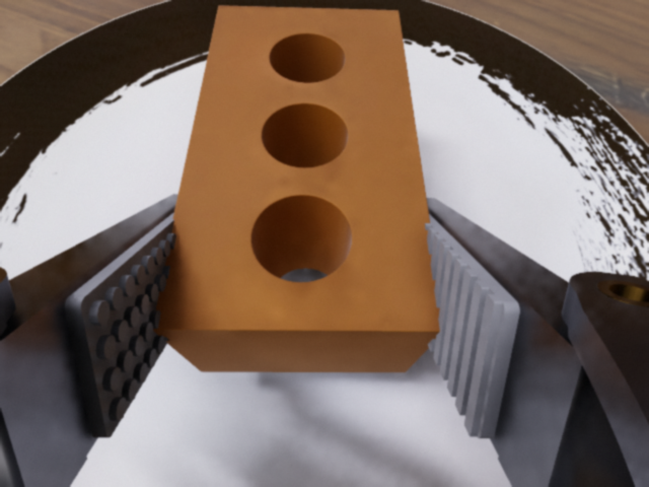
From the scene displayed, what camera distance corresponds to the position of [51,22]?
0.660 feet

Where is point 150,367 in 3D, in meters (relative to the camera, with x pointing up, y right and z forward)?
(-0.021, -0.029, 0.068)

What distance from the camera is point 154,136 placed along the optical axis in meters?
0.164

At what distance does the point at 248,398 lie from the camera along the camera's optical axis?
0.389ft

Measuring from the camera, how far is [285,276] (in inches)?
5.39

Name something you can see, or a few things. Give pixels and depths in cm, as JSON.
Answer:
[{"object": "orange brick", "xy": [290, 187], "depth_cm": 8.6}]

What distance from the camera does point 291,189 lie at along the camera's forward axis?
0.283ft

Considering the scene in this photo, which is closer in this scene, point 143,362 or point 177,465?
point 143,362

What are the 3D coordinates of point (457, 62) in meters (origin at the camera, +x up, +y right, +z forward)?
(0.080, 0.059, 0.180)

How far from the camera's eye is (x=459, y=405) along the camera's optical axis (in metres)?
0.062

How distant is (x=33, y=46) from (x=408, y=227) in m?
0.211

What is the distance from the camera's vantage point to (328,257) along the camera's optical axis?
10.7cm

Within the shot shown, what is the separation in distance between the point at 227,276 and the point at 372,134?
4.7 centimetres

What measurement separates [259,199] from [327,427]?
0.071m

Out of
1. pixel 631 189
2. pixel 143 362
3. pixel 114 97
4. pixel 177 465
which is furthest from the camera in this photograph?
pixel 114 97

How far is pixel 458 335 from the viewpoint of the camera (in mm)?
63

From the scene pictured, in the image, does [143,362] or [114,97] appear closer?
[143,362]

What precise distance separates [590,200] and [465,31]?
92mm
